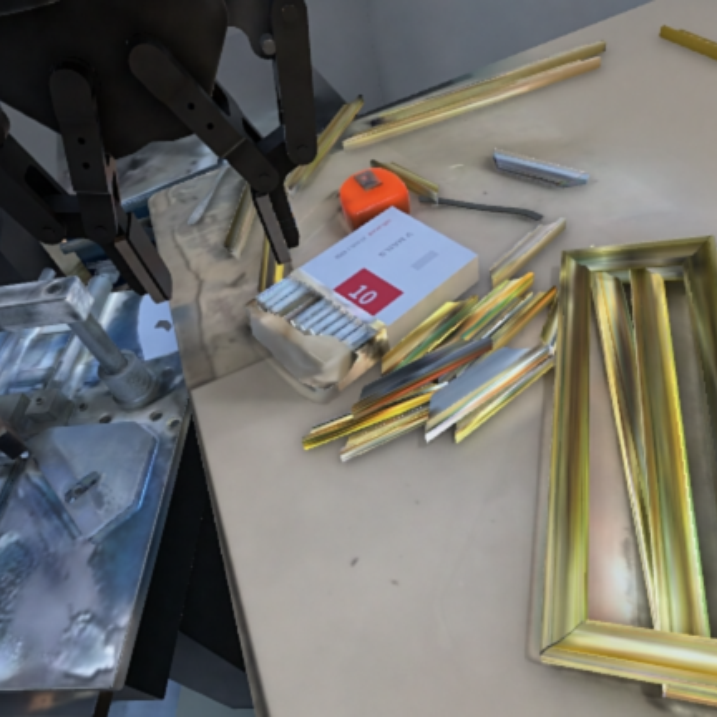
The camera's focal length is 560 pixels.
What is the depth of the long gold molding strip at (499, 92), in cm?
73.2
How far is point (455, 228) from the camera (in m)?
0.576
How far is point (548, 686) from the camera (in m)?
0.308
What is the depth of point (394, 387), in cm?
42.3
